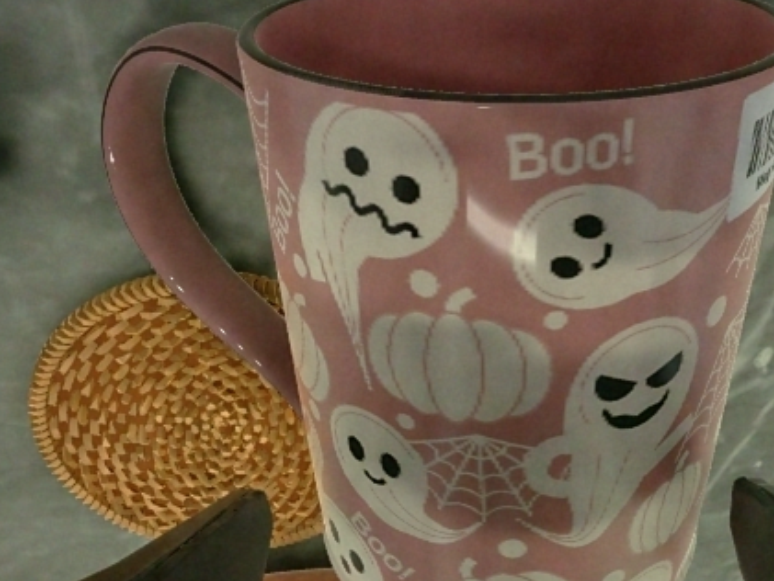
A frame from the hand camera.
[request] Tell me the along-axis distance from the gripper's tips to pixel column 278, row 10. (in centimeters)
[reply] 4.9
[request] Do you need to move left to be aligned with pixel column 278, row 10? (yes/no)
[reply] yes
